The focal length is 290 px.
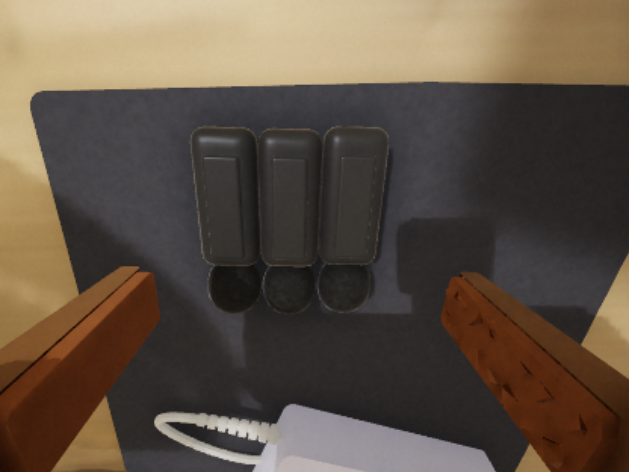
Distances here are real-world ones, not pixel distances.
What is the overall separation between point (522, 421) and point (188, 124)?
0.331 feet

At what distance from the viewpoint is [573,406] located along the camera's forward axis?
3.7cm

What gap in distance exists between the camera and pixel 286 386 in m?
0.123

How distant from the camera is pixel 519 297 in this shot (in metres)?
0.114

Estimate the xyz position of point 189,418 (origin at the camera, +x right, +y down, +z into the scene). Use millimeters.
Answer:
(-50, 73, 114)

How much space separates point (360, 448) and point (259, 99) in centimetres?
13.5

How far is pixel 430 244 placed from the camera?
0.104 meters

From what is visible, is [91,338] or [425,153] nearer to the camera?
[91,338]

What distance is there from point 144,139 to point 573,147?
0.133 metres

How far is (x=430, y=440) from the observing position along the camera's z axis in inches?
5.32

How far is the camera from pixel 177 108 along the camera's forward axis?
0.085 meters

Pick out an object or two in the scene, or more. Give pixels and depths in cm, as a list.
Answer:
- white power adapter (339,468): 10.9 cm
- black rounded block (235,229): 8.3 cm

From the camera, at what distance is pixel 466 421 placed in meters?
0.135

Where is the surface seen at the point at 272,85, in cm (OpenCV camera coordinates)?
(-1.2, -4.3, 8.5)

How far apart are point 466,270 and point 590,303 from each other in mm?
52

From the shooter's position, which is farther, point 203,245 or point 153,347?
point 153,347

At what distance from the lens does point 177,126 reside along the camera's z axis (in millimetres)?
87

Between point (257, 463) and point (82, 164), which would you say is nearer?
point (82, 164)
